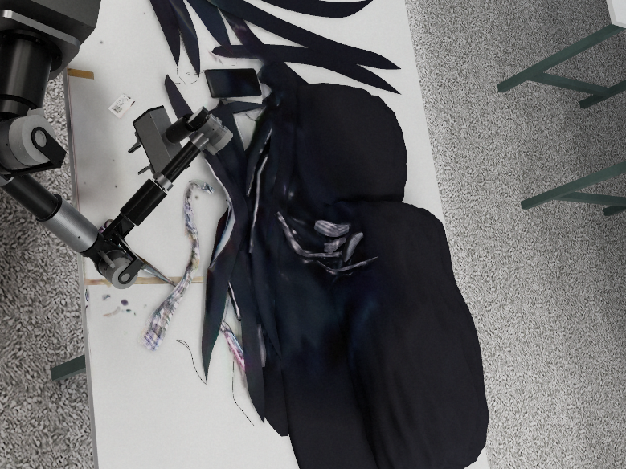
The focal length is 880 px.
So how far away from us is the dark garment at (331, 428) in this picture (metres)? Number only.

2.29

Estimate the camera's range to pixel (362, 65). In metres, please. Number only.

2.76

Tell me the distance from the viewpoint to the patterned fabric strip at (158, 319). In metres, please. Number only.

2.08

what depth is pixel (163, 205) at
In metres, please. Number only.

2.18

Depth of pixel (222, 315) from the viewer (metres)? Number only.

2.19

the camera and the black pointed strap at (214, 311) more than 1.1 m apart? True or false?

True.

